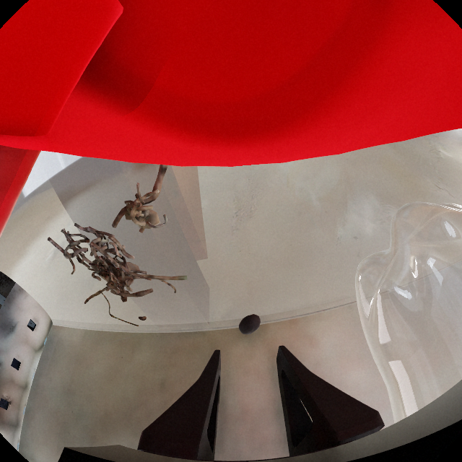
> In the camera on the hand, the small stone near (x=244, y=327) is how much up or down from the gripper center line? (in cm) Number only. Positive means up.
0.6
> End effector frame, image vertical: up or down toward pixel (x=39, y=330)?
down
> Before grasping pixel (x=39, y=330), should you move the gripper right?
no
